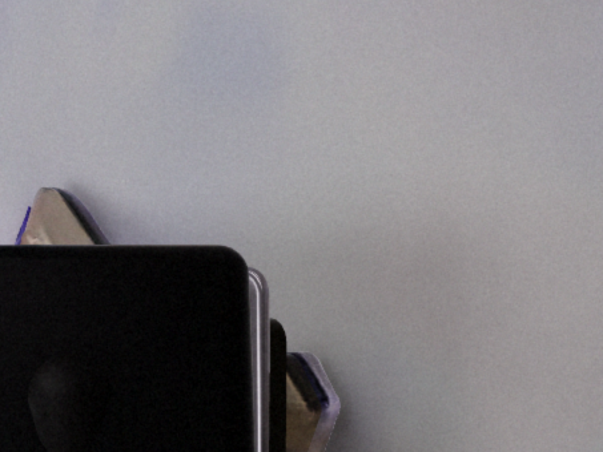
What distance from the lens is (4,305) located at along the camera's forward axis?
7.6 centimetres

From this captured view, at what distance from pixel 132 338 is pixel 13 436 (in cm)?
1.8

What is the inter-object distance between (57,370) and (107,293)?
1.2cm

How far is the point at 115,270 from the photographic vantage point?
81 mm

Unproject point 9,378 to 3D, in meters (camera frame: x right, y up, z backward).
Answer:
(-0.033, -0.017, -0.072)

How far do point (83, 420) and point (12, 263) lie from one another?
0.89 inches

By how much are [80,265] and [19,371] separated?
0.015 m

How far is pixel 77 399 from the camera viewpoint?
7.0cm

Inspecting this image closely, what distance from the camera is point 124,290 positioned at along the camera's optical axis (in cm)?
8.0

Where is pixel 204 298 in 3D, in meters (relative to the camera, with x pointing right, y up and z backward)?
(-0.011, -0.009, -0.081)

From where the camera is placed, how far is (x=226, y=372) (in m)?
0.076

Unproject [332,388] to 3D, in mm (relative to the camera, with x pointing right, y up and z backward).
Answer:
(17, -83, -348)

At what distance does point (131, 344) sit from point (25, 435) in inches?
0.63

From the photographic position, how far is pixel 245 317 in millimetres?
82

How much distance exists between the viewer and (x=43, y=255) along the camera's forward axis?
0.265 feet

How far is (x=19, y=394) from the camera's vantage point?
7.1cm

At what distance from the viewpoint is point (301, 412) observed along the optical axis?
328 millimetres
